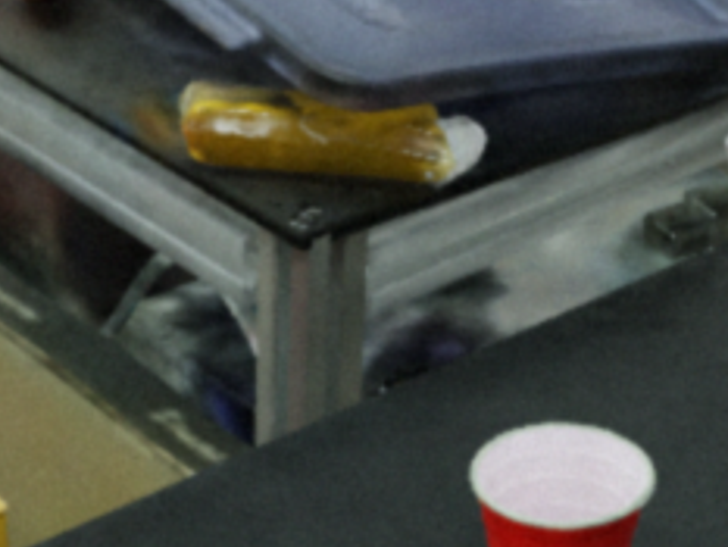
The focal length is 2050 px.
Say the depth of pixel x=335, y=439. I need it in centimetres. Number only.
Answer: 109
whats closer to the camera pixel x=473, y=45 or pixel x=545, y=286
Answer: pixel x=473, y=45
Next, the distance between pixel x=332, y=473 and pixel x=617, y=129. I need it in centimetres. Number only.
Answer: 32
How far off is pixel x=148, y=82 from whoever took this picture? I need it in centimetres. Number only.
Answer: 129
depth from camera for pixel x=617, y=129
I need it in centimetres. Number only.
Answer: 126
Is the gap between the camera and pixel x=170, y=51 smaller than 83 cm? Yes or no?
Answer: no
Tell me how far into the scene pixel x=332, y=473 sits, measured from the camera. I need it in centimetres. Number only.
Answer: 106
